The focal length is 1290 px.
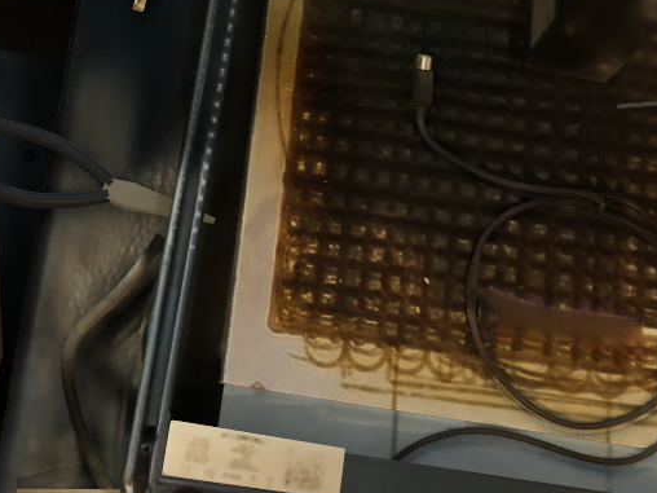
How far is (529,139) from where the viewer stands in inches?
34.13

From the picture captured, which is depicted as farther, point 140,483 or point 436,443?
point 436,443

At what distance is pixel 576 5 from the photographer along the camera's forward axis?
75.7cm

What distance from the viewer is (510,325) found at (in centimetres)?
83.0

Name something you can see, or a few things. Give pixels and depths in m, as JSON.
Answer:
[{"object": "long thin cable", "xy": [423, 61], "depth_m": 0.862}, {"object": "grey handled pliers", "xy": [142, 199], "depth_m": 0.807}]

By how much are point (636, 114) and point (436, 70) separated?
14.3 cm

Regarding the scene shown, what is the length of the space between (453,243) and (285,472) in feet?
0.664

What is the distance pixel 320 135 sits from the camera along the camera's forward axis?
33.18 inches

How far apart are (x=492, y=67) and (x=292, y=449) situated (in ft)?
1.011

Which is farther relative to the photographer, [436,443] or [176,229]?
[436,443]

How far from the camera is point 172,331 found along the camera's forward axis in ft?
2.412

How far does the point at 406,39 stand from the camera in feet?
2.858

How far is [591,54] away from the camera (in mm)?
815

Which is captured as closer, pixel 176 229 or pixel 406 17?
pixel 176 229

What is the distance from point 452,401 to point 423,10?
0.876 feet

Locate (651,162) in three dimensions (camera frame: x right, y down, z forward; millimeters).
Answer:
(220, -57, 877)

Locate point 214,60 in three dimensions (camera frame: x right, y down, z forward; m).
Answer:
(-0.070, -0.113, 0.787)

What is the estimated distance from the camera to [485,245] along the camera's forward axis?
84.2 centimetres
